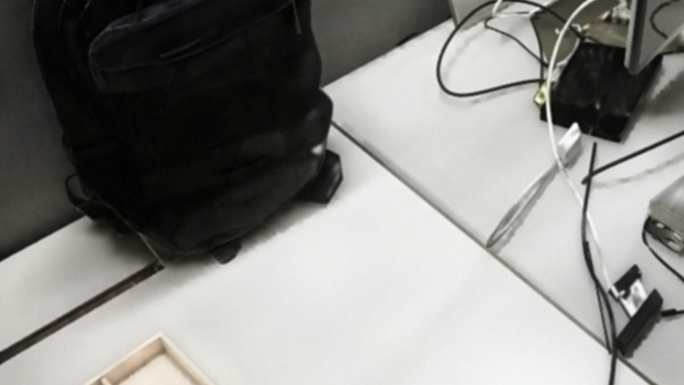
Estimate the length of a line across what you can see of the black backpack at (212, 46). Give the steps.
True size ≈ 35.2 cm
Edges: (44, 84), (311, 25)
Apparent size = √((311 − 44)² + (84 − 25)²) = 273 px
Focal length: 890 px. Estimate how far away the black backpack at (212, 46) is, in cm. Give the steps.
Depth = focal length × true size ÷ apparent size = 890 × 35.2 ÷ 273 = 114.8 cm
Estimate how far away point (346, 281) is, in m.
1.18
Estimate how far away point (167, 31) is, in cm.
104.9
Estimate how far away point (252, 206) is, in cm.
124.1
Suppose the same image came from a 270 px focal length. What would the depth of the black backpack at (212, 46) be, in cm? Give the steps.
Depth = focal length × true size ÷ apparent size = 270 × 35.2 ÷ 273 = 34.8 cm
